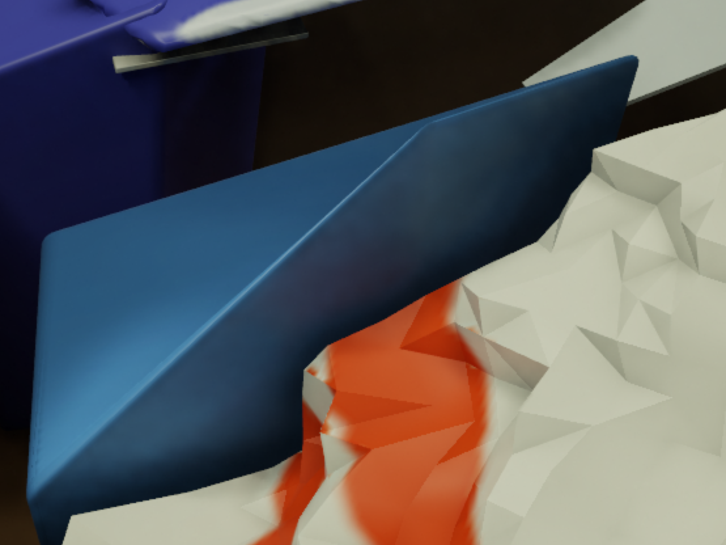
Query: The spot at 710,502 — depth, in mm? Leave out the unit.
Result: 309
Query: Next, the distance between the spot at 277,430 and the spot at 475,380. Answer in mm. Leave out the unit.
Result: 50
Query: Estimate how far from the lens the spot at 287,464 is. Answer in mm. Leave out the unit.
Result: 334
